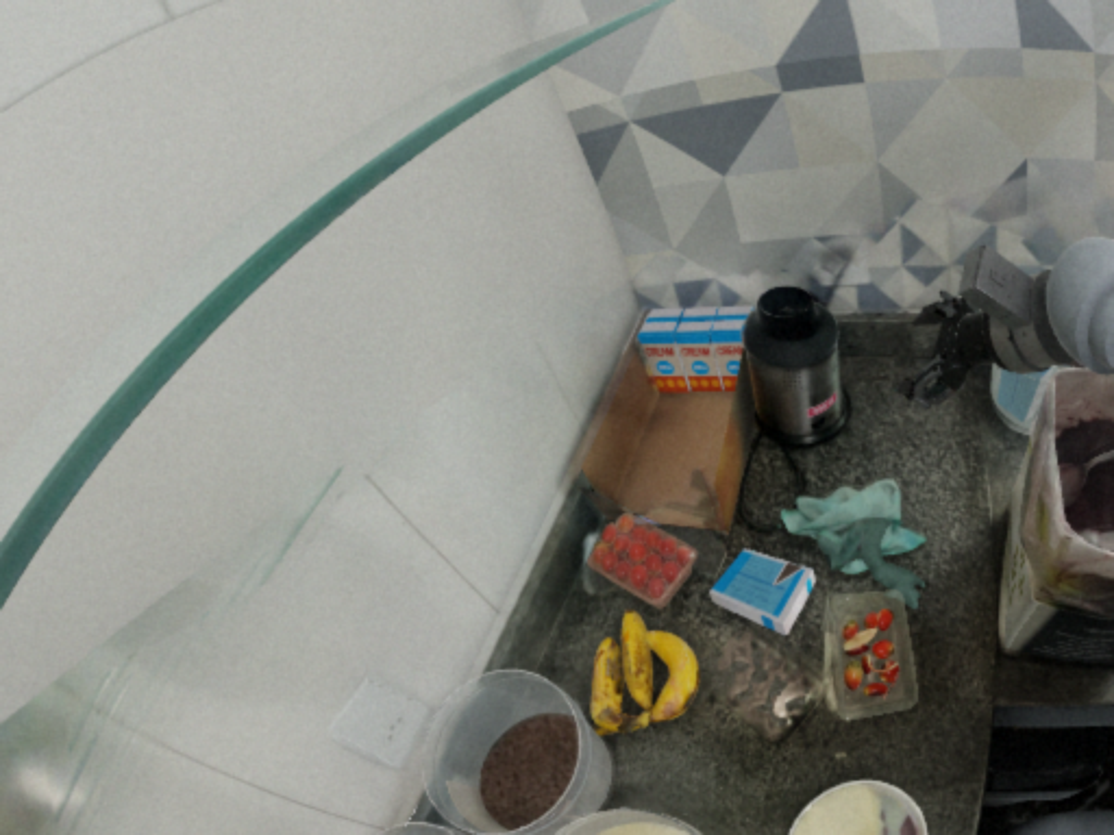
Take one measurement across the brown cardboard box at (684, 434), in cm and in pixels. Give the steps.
Physical size ~ 22.2 cm
Edge pixels: (603, 423), (750, 444)
Size in pixels = sqrt((750 - 603)**2 + (444 - 423)**2) = 148 px
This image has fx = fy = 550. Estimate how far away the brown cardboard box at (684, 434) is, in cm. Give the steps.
Depth = focal length * physical size / size in pixels = 550 * 22.2 / 148 = 82.5 cm
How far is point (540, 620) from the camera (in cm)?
68.6
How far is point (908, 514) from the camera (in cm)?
61.7
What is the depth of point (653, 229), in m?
0.85
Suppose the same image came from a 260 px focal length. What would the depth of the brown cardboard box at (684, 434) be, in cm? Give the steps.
Depth = focal length * physical size / size in pixels = 260 * 22.2 / 148 = 39.0 cm
